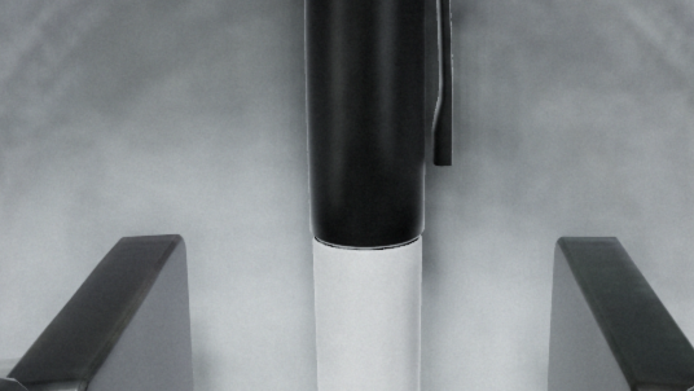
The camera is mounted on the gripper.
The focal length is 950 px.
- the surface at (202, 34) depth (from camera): 12.1 cm
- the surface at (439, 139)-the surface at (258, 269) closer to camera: the surface at (439, 139)
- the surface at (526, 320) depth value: 13.0 cm
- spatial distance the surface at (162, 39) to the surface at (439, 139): 4.1 cm
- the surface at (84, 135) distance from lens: 12.5 cm
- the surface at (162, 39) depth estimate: 12.1 cm
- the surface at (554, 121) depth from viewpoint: 12.2 cm
